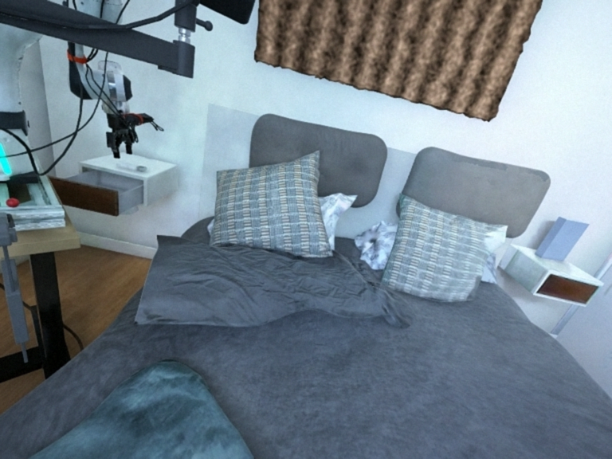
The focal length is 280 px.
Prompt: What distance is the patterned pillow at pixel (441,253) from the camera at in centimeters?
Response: Roughly 116 cm.

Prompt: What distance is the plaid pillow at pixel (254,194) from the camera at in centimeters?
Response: Roughly 109 cm.

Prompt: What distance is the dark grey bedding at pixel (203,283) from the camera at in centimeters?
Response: Roughly 73 cm.

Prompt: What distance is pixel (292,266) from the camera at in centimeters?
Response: Roughly 96 cm.

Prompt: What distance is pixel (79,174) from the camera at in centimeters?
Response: Roughly 122 cm.

